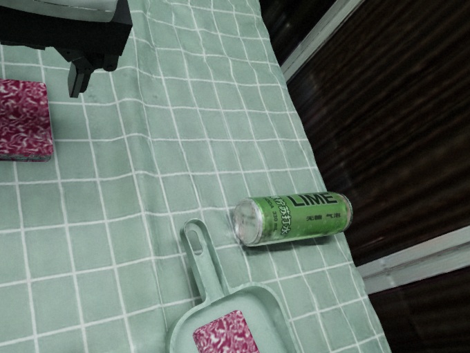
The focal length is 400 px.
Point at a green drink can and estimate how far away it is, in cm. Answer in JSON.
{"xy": [311, 220], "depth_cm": 45.4}
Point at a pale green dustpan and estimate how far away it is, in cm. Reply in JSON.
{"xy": [267, 310], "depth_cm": 42.8}
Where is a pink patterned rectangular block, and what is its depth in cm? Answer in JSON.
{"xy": [213, 340], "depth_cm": 39.0}
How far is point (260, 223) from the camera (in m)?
0.420
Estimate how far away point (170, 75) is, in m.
0.522
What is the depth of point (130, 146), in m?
0.437
